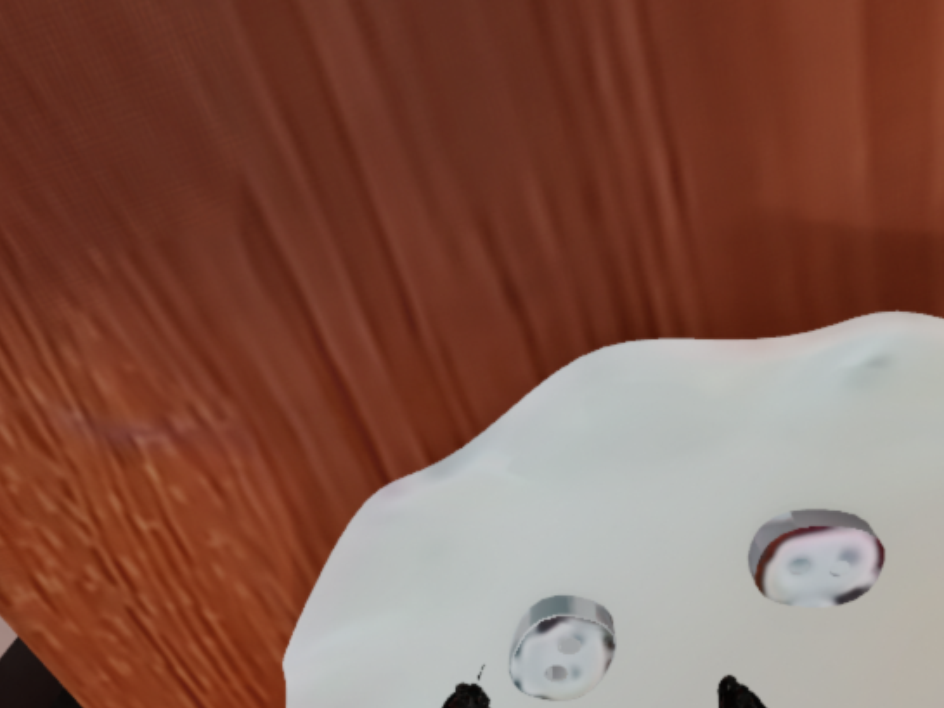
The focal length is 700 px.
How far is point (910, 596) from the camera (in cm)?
15.7
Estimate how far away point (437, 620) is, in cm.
14.4
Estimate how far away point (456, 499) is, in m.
0.123
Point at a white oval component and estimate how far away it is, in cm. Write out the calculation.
Pixel: (846, 549)
Endpoints: (748, 558), (885, 558)
Apparent size = 885 - 748 = 137 px
Actual size: about 2.7 cm
Depth = focal length * actual size / apparent size = 700 * 2.7 / 137 = 13.8 cm
